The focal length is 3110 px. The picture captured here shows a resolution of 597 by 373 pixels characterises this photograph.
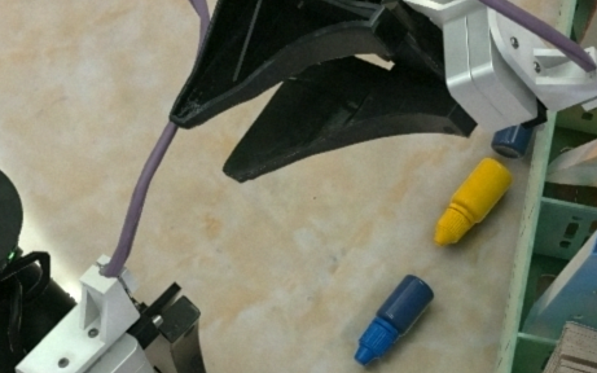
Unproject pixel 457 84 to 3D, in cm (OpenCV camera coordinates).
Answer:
(6.9, -4.4, 134.4)

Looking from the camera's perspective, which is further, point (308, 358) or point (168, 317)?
point (308, 358)

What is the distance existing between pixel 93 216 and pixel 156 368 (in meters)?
0.25

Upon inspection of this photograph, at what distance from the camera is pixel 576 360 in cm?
158.7

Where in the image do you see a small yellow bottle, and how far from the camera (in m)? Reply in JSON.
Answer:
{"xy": [492, 178], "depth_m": 1.808}

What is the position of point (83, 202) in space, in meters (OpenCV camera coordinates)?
(-0.125, 0.009, 1.812)

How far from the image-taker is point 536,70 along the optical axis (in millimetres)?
1363

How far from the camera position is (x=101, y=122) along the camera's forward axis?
6.001 feet

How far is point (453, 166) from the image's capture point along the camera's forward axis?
1.83m

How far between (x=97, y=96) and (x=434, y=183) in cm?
20.5

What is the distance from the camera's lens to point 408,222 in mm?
1819

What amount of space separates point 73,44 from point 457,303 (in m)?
0.28

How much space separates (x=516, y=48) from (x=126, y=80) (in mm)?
527

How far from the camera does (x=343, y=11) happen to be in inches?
54.45

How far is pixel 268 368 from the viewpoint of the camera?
1.78 metres

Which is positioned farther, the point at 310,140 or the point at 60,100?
the point at 60,100

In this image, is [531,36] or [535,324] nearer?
[531,36]

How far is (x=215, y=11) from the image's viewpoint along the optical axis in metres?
1.43
